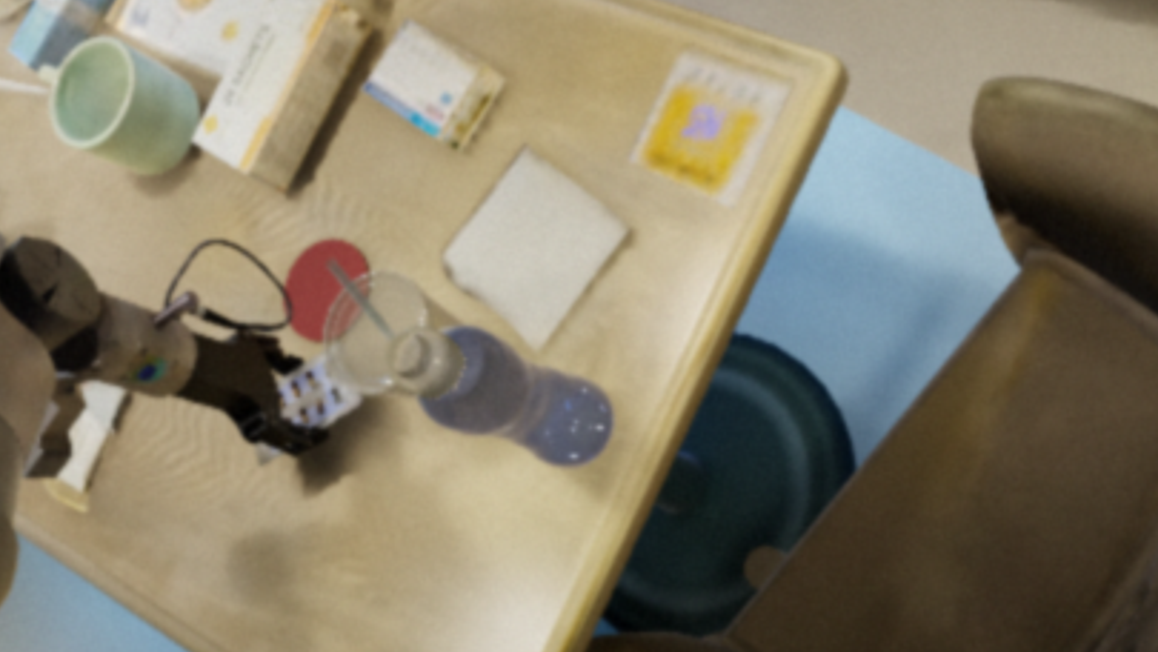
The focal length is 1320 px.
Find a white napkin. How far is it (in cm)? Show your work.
Position in the image: (567, 235)
Edge pixels: (485, 305), (578, 186)
Size in the image = sqrt((578 - 485)^2 + (305 - 186)^2) = 151 px
True size ≈ 11.9 cm
Distance = focal length * true size / size in the image = 1320 * 11.9 / 151 = 104.0 cm
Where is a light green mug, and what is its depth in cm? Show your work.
Position in the image: (101, 95)
Edge pixels: (88, 152), (145, 54)
Size in the image = sqrt((145 - 88)^2 + (152 - 54)^2) = 113 px
True size ≈ 9.8 cm
Distance = focal length * true size / size in the image = 1320 * 9.8 / 113 = 114.5 cm
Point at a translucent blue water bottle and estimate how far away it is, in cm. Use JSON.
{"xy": [558, 433], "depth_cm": 93.0}
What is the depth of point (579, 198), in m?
1.022
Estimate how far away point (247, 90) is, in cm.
111.1
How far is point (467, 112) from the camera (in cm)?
106.3
